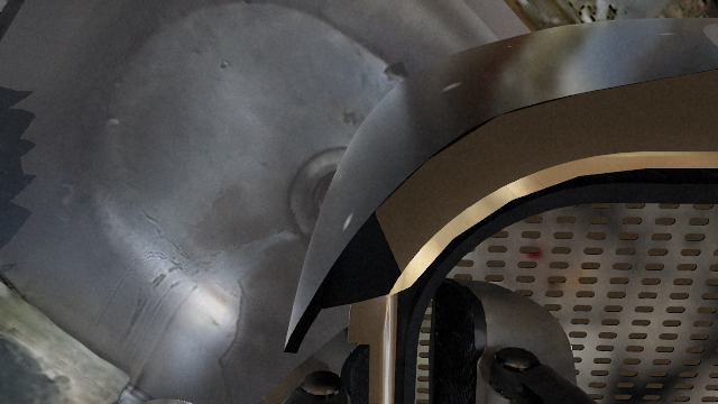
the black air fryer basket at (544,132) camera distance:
8 cm
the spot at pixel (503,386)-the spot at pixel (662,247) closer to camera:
The spot at pixel (503,386)
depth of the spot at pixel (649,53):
10 cm
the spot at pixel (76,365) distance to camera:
26 cm
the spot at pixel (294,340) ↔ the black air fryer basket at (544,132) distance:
7 cm
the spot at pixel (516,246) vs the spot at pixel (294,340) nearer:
The spot at pixel (294,340)
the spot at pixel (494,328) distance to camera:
9 cm
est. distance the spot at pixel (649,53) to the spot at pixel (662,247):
14 cm
